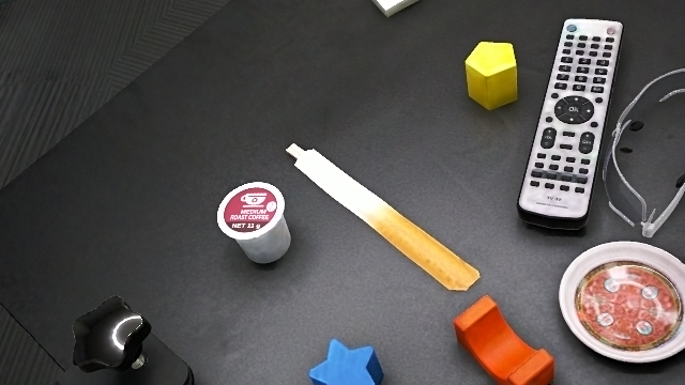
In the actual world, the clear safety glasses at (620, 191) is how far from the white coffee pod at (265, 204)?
The distance is about 24.8 cm.
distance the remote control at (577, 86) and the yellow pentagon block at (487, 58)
The distance is about 7.3 cm.
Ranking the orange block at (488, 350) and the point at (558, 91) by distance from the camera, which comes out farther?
The point at (558, 91), I'd say.
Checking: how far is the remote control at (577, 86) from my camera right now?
About 58.4 cm.
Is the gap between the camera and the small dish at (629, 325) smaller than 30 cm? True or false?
false
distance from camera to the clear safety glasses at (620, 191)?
The depth is 51.4 cm.
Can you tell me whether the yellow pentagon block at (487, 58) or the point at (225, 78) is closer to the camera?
The yellow pentagon block at (487, 58).
